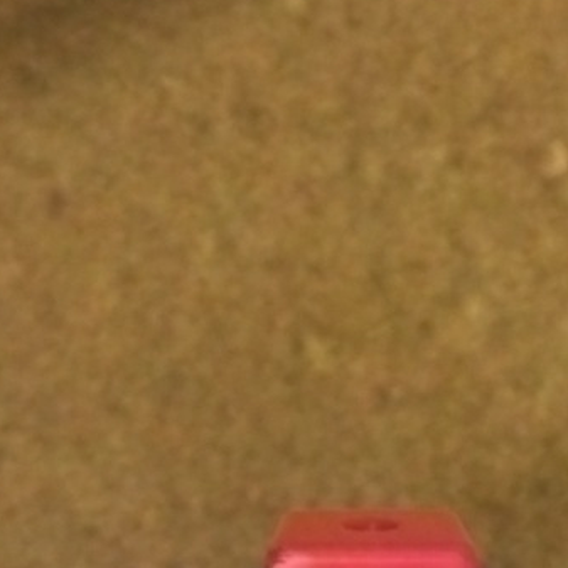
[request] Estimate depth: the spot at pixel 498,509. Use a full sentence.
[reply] The depth of the spot at pixel 498,509 is 35.0cm.
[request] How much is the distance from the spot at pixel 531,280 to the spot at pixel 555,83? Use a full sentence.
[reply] The segment joining the spot at pixel 531,280 and the spot at pixel 555,83 has a length of 7.3cm.
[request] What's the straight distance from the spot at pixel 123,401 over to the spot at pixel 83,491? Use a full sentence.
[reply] The 3D distance between the spot at pixel 123,401 and the spot at pixel 83,491 comes to 3.5cm.
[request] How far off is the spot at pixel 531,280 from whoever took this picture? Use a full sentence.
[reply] The range from the camera to the spot at pixel 531,280 is 35.5cm.
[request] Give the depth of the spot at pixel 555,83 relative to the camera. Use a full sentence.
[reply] Relative to the camera, the spot at pixel 555,83 sits at a depth of 36.0cm.
